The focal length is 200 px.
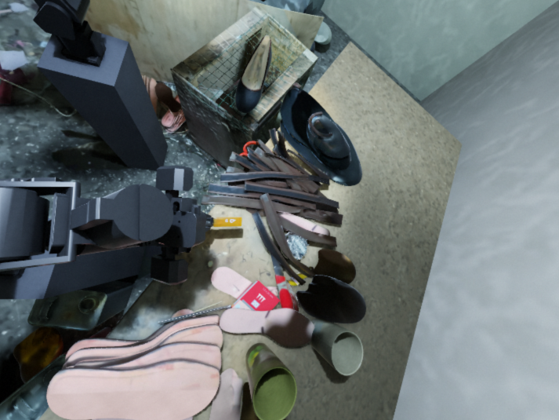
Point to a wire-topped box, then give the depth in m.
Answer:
(206, 129), 0.766 m

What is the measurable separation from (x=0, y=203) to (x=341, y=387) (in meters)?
0.650

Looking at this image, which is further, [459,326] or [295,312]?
[459,326]

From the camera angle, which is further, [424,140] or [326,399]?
[424,140]

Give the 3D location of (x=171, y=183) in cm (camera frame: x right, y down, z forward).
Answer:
(-16.7, -4.3, 30.6)

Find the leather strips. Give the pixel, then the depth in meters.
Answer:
(292,220), 0.514 meters

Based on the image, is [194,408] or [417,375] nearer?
[194,408]

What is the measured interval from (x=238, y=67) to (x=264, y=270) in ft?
3.225

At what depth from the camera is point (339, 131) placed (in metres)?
0.547

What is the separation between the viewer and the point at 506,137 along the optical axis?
2.558 ft

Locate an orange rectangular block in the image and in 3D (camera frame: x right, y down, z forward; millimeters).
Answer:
[215,220], at (-131, 18, 407)

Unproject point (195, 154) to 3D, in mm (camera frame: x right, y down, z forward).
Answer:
(-434, -293, 1018)

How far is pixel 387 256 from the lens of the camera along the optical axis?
61.2 cm

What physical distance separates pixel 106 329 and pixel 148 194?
0.872m

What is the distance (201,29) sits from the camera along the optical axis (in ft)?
2.485

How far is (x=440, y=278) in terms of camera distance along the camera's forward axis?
67.8 cm

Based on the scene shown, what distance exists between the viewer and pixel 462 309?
57.5 cm

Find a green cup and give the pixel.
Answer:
[279, 403]

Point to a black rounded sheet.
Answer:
[346,301]

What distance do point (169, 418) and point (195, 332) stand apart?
0.136m

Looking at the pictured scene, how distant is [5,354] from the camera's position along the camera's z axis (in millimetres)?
690

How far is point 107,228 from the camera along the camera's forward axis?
0.587 ft
